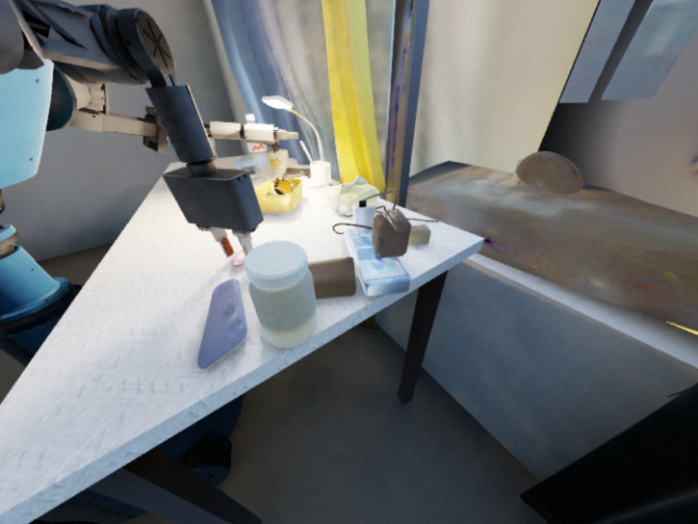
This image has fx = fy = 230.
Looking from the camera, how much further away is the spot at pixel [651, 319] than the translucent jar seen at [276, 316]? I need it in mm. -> 230
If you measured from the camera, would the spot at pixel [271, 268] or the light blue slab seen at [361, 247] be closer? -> spot at pixel [271, 268]
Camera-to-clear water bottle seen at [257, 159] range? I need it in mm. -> 850
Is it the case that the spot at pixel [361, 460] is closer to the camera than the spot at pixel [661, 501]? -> No
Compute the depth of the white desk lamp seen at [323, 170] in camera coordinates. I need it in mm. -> 796
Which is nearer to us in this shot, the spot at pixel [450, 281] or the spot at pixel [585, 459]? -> spot at pixel [585, 459]
